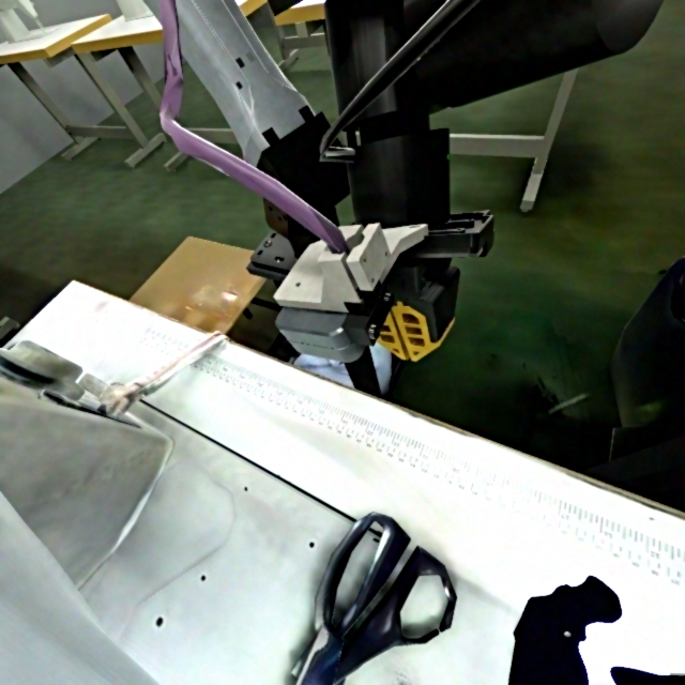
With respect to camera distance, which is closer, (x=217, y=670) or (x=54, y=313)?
(x=217, y=670)

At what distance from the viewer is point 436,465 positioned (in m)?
0.27

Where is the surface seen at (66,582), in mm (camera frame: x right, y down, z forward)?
(-107, 93, 119)

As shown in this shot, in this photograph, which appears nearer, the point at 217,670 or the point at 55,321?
the point at 217,670

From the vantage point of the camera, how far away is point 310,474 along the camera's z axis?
282 millimetres

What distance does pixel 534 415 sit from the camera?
3.247 feet

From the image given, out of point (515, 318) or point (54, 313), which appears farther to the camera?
point (515, 318)

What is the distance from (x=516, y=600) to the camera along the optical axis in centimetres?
21.2

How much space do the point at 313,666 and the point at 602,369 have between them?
3.965 feet

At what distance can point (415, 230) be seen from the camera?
0.487ft

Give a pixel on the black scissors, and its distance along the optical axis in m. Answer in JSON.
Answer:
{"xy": [323, 655], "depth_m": 0.207}

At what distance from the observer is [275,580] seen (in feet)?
0.81

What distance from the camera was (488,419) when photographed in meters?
1.01

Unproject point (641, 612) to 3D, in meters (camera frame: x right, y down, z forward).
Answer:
(0.192, 0.174, 0.197)

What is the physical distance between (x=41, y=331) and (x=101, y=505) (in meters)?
0.37

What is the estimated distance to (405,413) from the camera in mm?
293

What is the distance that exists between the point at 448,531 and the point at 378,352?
0.79 meters

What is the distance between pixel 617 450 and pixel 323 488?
0.92 m
